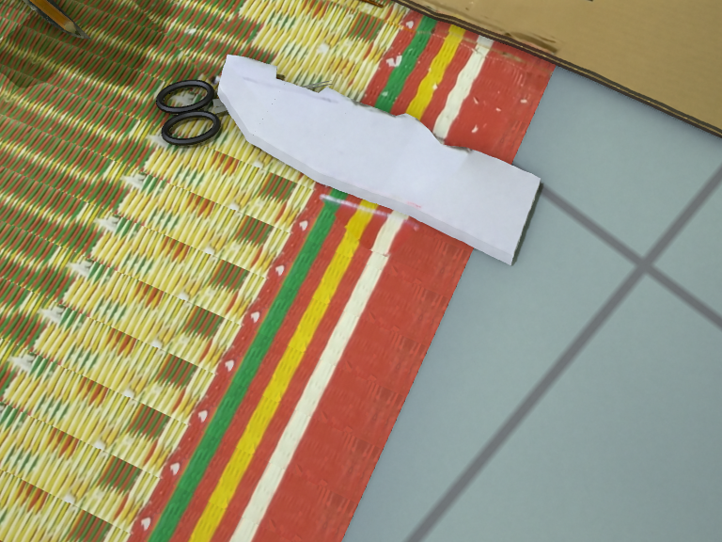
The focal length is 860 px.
The orange pencil at x=46, y=9 is how far from the camera?
1. 63.4 cm 2. 116.4 cm
Answer:
1
More than 40 cm between the camera and the white foam board offcut at x=410, y=164?
1. No 2. Yes
Answer:
2
What's the depth to pixel x=664, y=116?
1. 132.2 cm 2. 557.2 cm 3. 64.4 cm 4. 271.5 cm
Answer:
3
